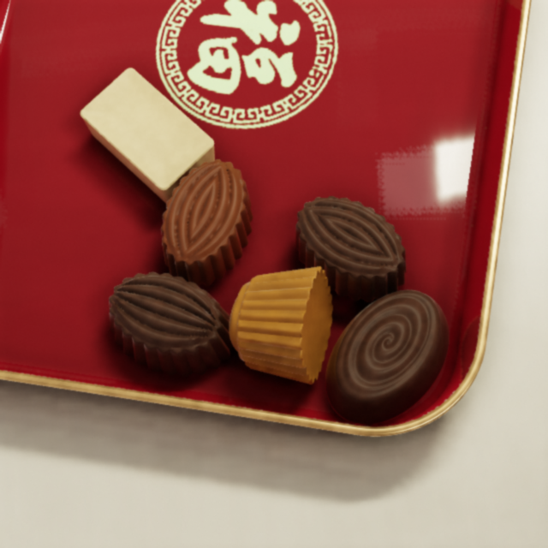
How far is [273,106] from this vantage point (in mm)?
419

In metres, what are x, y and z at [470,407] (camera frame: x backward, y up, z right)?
(-0.385, -0.037, 0.054)

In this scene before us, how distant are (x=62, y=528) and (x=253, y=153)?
12.1 cm

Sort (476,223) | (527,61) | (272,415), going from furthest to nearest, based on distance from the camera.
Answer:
1. (527,61)
2. (476,223)
3. (272,415)

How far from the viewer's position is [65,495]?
384 millimetres

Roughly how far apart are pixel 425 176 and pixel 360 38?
0.050 m

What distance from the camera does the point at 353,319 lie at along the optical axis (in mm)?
384

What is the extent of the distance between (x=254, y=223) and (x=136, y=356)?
52mm

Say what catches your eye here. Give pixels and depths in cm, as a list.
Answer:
- dark oval chocolate (354, 271): 37.9 cm
- brown chocolate (225, 213): 38.7 cm
- white chocolate (156, 145): 40.2 cm
- golden chocolate (268, 339): 36.7 cm

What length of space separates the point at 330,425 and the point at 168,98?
12.0 centimetres

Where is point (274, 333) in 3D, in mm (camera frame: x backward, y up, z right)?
(-367, -16, 0)

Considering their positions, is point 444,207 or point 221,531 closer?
point 221,531

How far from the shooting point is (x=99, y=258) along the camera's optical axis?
0.405 metres

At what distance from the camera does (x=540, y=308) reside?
0.394m

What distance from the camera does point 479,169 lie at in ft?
1.330

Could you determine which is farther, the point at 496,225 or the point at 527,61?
the point at 527,61

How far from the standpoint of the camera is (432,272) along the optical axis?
0.396 m

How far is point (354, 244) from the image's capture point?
14.96 inches
